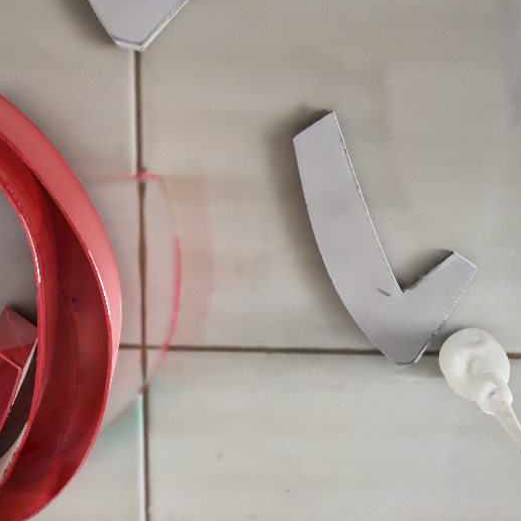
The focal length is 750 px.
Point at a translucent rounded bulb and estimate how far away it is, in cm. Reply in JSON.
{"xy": [473, 349], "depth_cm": 38.8}
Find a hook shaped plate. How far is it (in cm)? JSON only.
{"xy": [335, 197], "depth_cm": 37.0}
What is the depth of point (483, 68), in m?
0.349
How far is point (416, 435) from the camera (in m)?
0.439
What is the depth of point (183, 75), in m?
0.345
